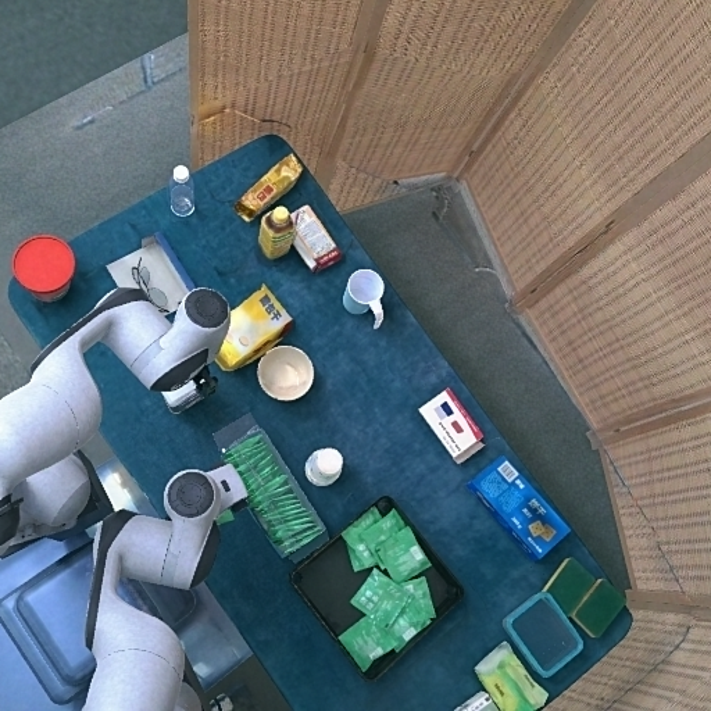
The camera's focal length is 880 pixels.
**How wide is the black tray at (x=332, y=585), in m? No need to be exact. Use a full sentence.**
The real width of the black tray at (x=332, y=585) is roughly 0.3m.

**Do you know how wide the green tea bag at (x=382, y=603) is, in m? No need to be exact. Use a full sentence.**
The green tea bag at (x=382, y=603) has a width of 0.1m.

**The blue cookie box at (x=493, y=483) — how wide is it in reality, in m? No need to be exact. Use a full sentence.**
Measured across, the blue cookie box at (x=493, y=483) comes to 0.1m.

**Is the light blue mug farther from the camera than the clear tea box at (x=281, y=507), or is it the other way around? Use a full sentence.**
Comparing the clear tea box at (x=281, y=507) and the light blue mug, the more distant object is the light blue mug.

